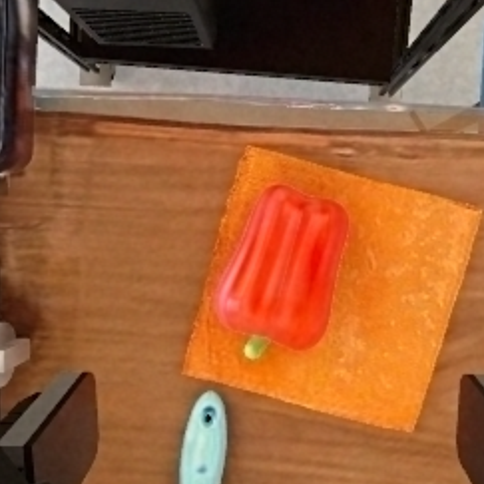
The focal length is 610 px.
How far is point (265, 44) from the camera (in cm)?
80.9
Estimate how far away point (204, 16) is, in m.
0.685
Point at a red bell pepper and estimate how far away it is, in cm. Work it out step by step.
Location: (273, 255)
Opposite edges: (256, 358), (308, 195)
Apparent size = sqrt((308 - 256)**2 + (358 - 195)**2) = 171 px
Real size ~ 6.8 cm
Depth = focal length * real size / apparent size = 610 * 6.8 / 171 = 24.3 cm
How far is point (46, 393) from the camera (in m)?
0.128
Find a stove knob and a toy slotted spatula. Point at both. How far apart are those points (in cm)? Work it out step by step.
Stove knob: pixel (0, 347), depth ~ 25.4 cm
Toy slotted spatula: pixel (204, 447), depth ~ 26.8 cm
Gap in the image plane ~ 9.5 cm
Depth gap = 26.8 - 25.4 = 1.4 cm
Distance = sqrt(gap in the image plane**2 + depth gap**2) = sqrt(9.5**2 + 1.4**2) = 9.6 cm
